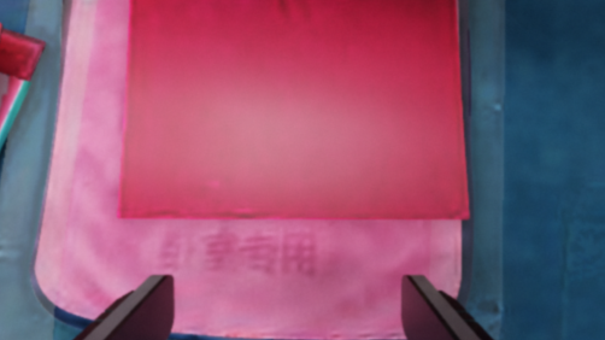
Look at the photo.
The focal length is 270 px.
For the fingertips to be even with the red notebook near (211, 65), the arm must advance 7.3 cm.
In the plane normal to the approach direction, the tool must move to align with the red notebook near (211, 65) by 5.4 cm left and 10.6 cm up.
With respect to the fingers, pixel (171, 214) is located on the left.
Reaching pixel (17, 36) means the fingers travel 19.7 cm left, 13.0 cm up and 8.8 cm forward.
Along the tool axis, pixel (171, 214) sits beyond the tool tip by 6.2 cm.
In the wrist camera frame, the gripper points at pixel (171, 214) by going up.
